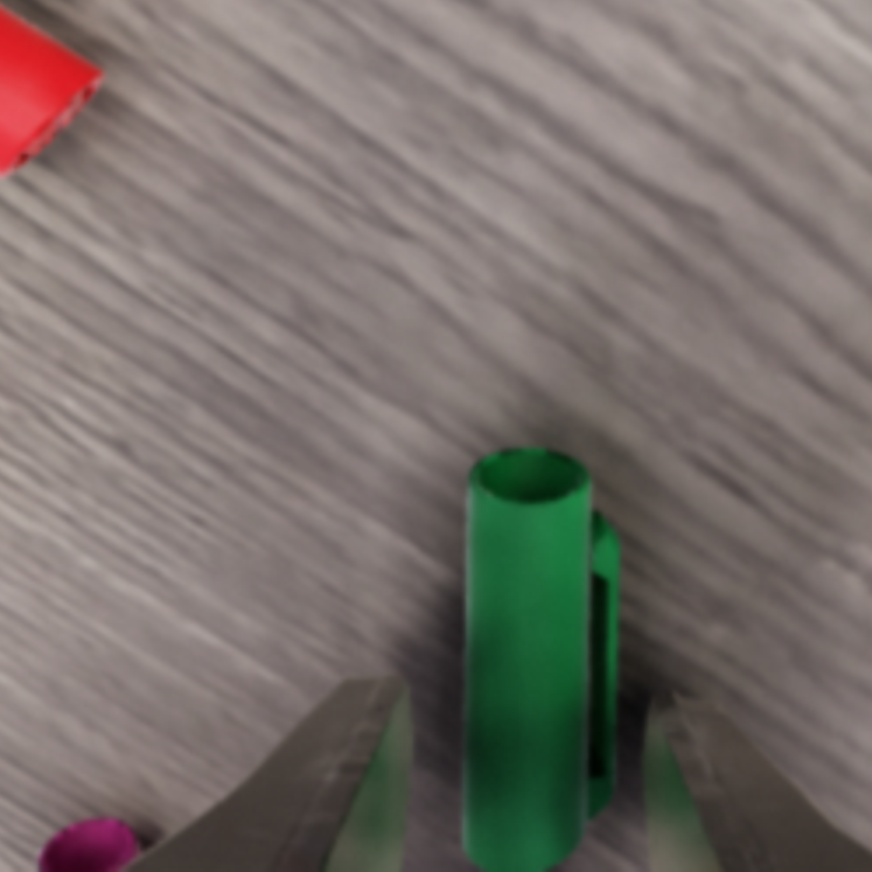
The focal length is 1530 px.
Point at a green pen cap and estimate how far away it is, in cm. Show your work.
Position in the image: (534, 803)
Edges: (466, 659), (615, 661)
Span in pixels = sqrt((615 - 466)^2 + (661 - 659)^2) = 149 px
Actual span: about 1.4 cm
Depth = focal length * actual span / span in pixels = 1530 * 1.4 / 149 = 14.4 cm
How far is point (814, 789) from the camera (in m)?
0.151
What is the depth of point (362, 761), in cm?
11.5
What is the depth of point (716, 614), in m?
0.144
